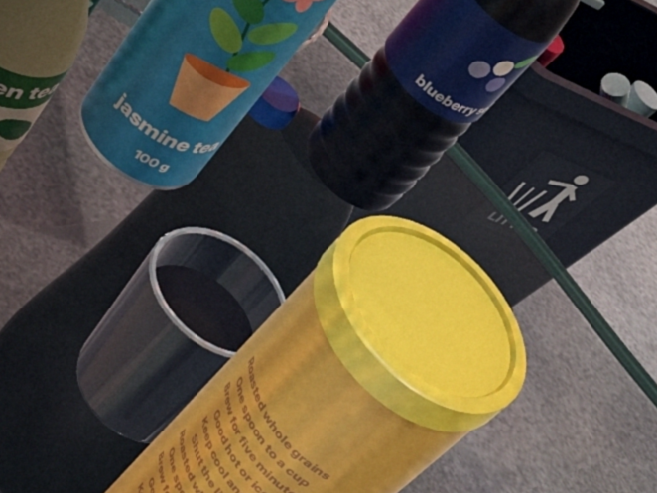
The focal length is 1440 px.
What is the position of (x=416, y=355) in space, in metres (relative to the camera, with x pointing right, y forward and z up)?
(0.024, 0.396, -0.030)

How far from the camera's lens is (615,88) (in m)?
1.195

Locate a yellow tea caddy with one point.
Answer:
[280,441]

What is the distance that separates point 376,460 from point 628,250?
52.62 inches

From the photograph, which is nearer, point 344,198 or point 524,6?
point 524,6

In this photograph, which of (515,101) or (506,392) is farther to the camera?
(515,101)

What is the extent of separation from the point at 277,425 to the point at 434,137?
13.34 inches

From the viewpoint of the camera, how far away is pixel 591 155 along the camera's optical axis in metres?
1.197

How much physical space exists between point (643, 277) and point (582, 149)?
1.731ft

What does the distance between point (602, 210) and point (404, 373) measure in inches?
35.52

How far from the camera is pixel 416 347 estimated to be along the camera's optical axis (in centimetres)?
39.8

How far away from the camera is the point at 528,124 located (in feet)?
3.814

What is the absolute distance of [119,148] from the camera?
0.668 m

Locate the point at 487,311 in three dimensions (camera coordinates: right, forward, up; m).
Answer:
(0.047, 0.428, -0.019)

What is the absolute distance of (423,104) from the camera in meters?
0.710

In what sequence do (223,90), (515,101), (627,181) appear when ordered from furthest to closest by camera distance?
(627,181), (515,101), (223,90)

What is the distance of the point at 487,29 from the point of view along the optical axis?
2.225 ft

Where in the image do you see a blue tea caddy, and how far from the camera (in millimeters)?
(154,110), 650 millimeters

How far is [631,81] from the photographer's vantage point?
1347mm
